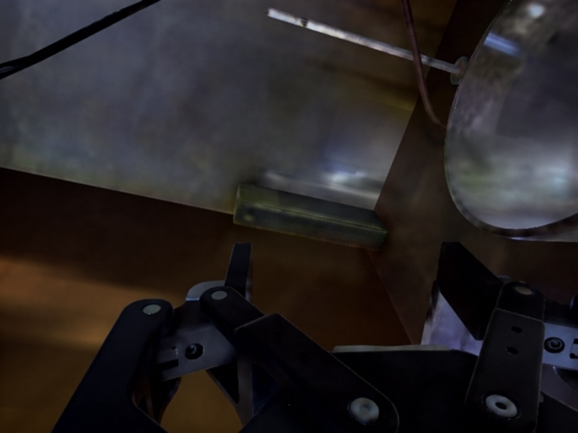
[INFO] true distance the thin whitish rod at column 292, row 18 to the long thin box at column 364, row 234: 17.1 centimetres
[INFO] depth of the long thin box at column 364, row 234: 32.6 centimetres
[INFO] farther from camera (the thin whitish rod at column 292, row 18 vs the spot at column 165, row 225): The spot at column 165, row 225
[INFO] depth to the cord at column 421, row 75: 22.1 centimetres
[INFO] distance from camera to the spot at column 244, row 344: 9.5 centimetres
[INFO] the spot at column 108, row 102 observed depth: 30.6 centimetres
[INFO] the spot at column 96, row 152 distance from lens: 32.3 centimetres
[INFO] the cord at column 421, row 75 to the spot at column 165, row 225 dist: 21.2 centimetres
